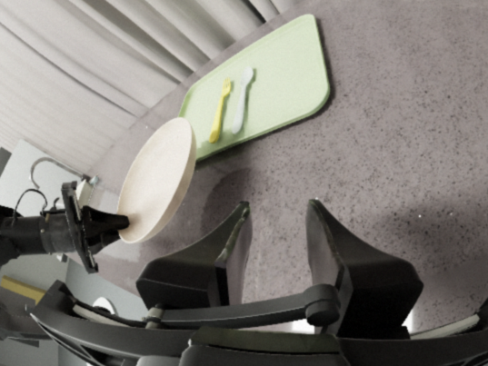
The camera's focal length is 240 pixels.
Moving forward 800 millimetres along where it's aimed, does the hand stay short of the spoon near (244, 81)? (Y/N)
N
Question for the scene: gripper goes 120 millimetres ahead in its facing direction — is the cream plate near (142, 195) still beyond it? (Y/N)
Y
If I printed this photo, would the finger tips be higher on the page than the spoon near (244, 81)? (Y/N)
N.
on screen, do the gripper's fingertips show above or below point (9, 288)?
In the 2D image, the gripper's fingertips are above point (9, 288).
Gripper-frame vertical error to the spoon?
Offset is 45 millimetres up.
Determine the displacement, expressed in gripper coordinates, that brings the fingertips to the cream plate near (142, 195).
It's 220 millimetres left, 115 millimetres down and 192 millimetres forward.
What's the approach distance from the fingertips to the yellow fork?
Looks like 281 millimetres.
